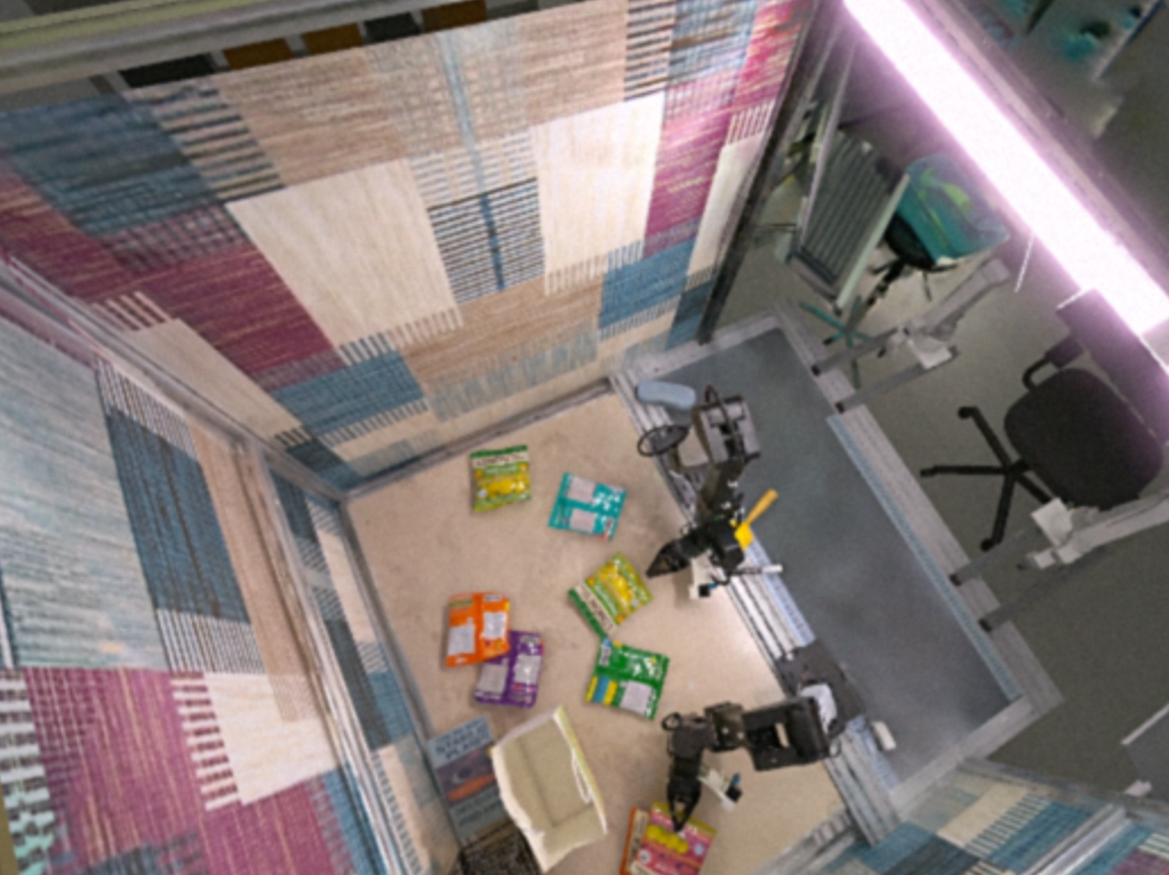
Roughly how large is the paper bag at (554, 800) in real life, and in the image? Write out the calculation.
Physical size: about 22.6 cm
Edge pixels: (517, 725), (578, 847)
Size in the image = sqrt((578 - 517)^2 + (847 - 725)^2) = 136 px
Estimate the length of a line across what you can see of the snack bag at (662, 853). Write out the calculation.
Physical size: about 12.7 cm
Edge pixels: (639, 844), (700, 869)
Size in the image = sqrt((700 - 639)^2 + (869 - 844)^2) = 66 px
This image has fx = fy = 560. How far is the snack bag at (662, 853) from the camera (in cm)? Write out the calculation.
Distance = focal length * physical size / size in the image = 560 * 12.7 / 66 = 107.8 cm
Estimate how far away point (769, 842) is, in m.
1.171
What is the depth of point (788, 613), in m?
1.329
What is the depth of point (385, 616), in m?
1.257
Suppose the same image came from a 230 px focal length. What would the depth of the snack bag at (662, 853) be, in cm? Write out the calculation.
Distance = focal length * physical size / size in the image = 230 * 12.7 / 66 = 44.3 cm
